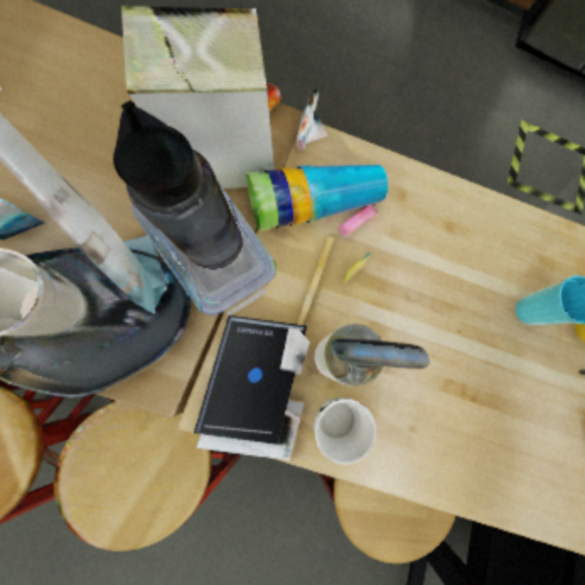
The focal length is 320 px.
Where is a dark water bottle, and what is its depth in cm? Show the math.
Pixel: (208, 235)
Endpoints: (163, 233), (225, 198)
Size in pixels = √((225 - 163)² + (233 - 198)²) = 71 px
Real size ≈ 7.6 cm
Distance = focal length · real size / size in pixels = 320 · 7.6 / 71 = 34.3 cm
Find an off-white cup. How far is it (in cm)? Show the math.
Pixel: (0, 279)
Endpoints: (9, 249), (9, 335)
Size in pixels = 335 - 249 = 86 px
Real size ≈ 11.1 cm
Distance = focal length · real size / size in pixels = 320 · 11.1 / 86 = 41.3 cm
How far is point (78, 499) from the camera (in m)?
0.608
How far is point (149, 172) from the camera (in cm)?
27.4
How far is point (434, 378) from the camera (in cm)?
55.6
